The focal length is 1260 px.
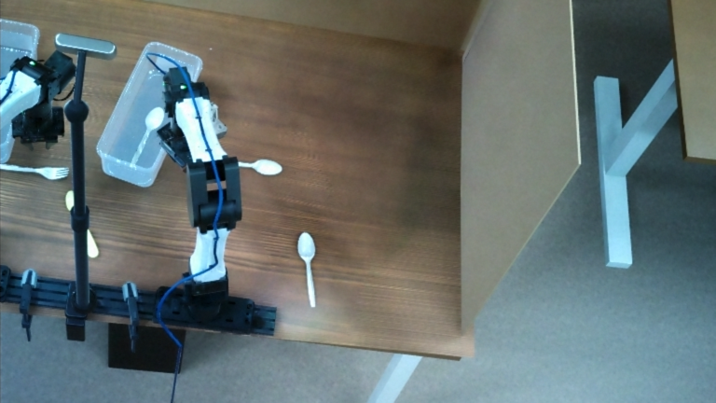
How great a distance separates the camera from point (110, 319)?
2584 mm

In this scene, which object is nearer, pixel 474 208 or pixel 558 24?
pixel 558 24

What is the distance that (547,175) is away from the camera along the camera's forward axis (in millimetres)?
2199

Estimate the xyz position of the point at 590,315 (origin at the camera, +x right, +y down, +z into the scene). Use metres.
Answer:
(0.671, 0.329, 3.623)

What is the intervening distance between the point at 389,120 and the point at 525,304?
926mm

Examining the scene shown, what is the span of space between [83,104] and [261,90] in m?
1.112

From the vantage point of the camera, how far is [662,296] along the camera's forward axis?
369.4 cm

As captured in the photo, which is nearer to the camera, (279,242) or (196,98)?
(196,98)

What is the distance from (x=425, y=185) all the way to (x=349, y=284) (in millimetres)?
313

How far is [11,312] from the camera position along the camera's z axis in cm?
255.4

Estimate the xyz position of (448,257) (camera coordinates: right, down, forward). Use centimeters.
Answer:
(20.2, 12.5, 278.8)

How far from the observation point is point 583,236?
147.26 inches

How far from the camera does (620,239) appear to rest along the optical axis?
3.718 m

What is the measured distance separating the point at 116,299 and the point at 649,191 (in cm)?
189.3

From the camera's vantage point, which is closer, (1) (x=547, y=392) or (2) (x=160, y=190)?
(2) (x=160, y=190)

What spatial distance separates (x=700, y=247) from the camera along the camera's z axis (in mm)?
3795

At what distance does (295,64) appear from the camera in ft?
9.681
